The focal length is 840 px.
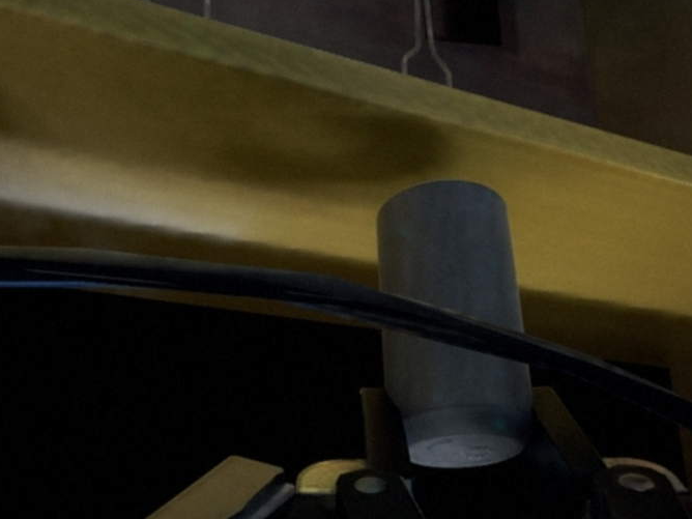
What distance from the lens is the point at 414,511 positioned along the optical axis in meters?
0.114

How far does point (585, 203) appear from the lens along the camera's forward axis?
21.9cm

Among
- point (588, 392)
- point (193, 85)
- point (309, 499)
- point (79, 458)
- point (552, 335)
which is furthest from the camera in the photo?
point (588, 392)

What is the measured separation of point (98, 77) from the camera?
161 mm

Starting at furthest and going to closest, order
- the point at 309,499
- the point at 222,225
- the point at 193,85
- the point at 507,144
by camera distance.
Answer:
the point at 222,225 → the point at 507,144 → the point at 193,85 → the point at 309,499

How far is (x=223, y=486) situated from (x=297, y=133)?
9.1 centimetres

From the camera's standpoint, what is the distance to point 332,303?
6.4 centimetres

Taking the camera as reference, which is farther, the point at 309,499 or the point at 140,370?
the point at 140,370

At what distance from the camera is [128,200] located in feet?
0.686

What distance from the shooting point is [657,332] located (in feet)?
1.073

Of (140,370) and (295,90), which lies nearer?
(295,90)

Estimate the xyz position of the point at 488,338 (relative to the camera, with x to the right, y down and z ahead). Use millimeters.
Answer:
(11, 6, 63)

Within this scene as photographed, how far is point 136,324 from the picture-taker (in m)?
0.273

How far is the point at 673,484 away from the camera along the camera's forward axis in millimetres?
131

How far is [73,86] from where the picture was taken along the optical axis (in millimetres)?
163

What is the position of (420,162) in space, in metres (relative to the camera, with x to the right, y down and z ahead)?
(0.017, -0.022, 0.196)

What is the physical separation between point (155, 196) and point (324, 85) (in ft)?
0.202

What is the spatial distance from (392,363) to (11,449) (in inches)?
5.52

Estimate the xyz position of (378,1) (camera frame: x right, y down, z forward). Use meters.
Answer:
(0.016, -0.124, 0.413)

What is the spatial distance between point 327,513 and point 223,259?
0.134 m

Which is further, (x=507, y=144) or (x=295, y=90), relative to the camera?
(x=507, y=144)

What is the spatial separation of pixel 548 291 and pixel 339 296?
22.7 cm

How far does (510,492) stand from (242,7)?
0.232 meters
